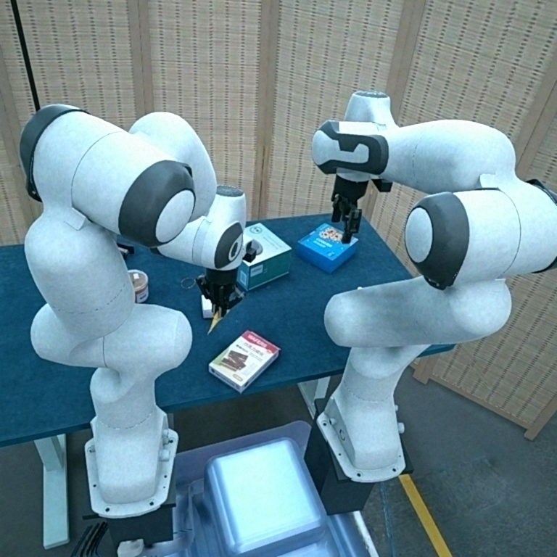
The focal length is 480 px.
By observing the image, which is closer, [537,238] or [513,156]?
[537,238]

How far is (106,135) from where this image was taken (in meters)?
0.531

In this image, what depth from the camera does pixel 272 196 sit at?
215.1 cm

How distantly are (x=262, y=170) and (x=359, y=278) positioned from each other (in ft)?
2.593

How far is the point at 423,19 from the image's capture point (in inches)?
59.43

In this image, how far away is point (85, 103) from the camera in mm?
1758

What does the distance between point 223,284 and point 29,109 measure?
115.5 cm

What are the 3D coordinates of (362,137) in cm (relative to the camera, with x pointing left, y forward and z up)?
(-13.5, 77.9, 22.8)

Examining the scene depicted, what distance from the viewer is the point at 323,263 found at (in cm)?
153.8

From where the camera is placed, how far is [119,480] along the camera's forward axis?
0.887 metres

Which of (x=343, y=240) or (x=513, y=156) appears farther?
(x=343, y=240)

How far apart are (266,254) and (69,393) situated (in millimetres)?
643

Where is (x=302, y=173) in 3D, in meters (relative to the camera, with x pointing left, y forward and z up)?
(-0.099, 2.020, 0.439)

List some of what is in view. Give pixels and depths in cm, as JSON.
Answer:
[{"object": "blue cookie box", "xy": [325, 246], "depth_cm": 155.7}]

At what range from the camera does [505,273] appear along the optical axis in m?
0.597

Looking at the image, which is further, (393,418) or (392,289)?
(393,418)

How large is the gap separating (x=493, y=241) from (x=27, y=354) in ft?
3.559

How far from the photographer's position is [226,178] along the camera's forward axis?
82.30 inches
